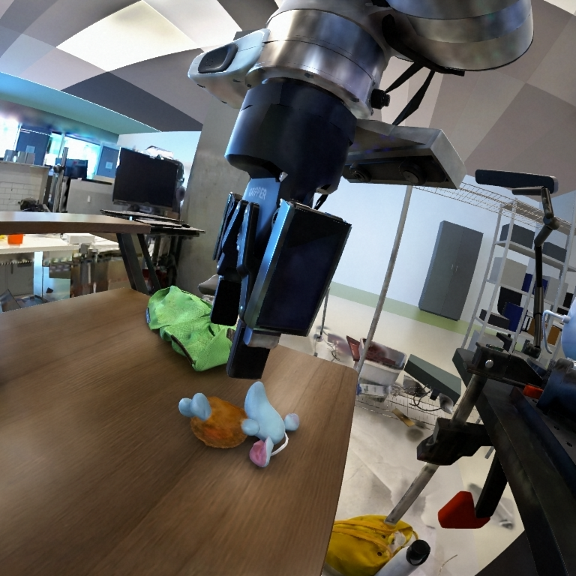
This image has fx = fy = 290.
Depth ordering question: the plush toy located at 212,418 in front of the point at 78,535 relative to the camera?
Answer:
No
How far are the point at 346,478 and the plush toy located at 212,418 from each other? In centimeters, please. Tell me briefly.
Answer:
109.4 centimetres or so.
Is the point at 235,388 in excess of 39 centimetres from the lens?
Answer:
No
